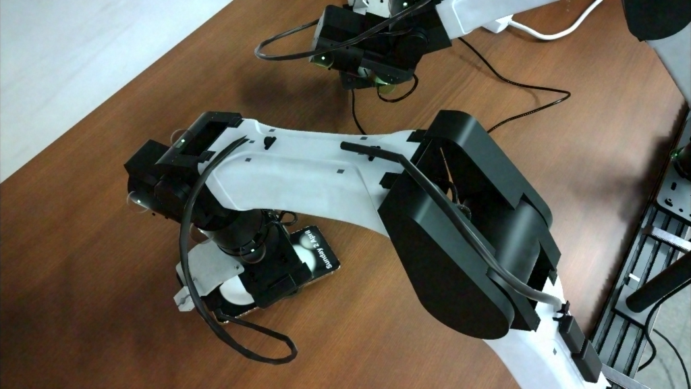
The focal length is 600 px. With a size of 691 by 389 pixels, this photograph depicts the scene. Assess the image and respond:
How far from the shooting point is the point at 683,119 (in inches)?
38.51

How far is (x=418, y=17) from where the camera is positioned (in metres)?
0.648

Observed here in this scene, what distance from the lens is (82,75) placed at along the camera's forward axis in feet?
2.645

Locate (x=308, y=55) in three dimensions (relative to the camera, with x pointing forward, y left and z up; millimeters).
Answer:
(623, 39, 146)

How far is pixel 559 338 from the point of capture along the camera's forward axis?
0.423 m

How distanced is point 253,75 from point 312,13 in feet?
0.583

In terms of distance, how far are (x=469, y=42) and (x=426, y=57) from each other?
0.090 m

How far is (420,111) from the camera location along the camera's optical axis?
933 millimetres

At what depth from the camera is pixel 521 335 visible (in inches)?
15.75

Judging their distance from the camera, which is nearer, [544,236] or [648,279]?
[544,236]

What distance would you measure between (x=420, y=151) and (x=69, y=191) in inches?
22.83

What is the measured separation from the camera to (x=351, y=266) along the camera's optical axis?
77.5cm

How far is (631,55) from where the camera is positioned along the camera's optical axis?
1.060 meters

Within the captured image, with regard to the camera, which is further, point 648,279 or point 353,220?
point 648,279

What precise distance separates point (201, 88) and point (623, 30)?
76.7 cm

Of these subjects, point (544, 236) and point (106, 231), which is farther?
point (106, 231)

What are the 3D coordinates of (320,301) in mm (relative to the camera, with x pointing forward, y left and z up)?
(744, 32, -133)
